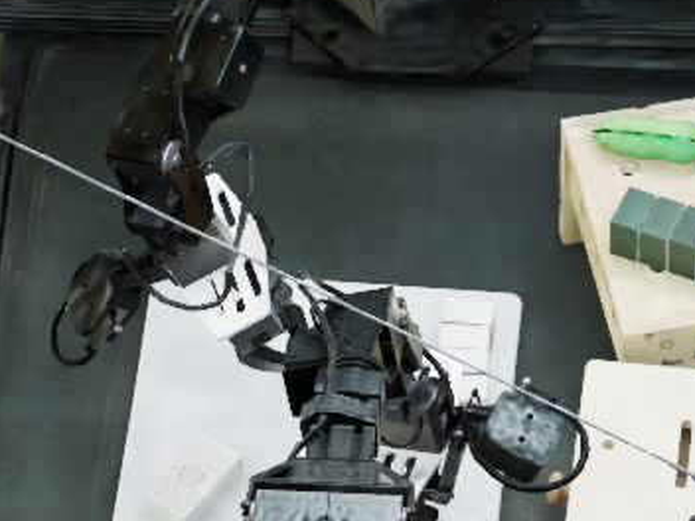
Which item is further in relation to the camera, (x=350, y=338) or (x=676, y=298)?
(x=676, y=298)

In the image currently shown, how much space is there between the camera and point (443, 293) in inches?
135.50

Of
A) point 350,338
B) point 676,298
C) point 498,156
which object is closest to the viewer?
point 350,338

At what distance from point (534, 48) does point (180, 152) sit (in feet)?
1.77

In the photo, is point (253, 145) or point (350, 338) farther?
point (253, 145)

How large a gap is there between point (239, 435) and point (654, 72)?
0.47 meters

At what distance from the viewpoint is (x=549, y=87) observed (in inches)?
140.86

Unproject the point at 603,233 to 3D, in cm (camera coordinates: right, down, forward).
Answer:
(18.3, -1.9, 331.7)

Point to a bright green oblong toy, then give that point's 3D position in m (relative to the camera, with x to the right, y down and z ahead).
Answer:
(658, 150), at (0.224, -0.079, 3.341)

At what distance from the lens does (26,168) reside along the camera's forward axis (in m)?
3.54

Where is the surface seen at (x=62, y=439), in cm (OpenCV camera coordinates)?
(-20.7, 13.0, 337.1)

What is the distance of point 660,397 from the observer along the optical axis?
324.4 cm

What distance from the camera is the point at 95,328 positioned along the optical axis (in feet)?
10.55

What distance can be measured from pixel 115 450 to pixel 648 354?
0.40m

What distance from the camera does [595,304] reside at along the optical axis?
3439 millimetres

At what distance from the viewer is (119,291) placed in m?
3.21

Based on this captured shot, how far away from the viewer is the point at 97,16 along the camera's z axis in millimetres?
3610

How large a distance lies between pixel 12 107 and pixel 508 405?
645 millimetres

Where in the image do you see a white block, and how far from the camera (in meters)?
(206, 484), 3.307 meters
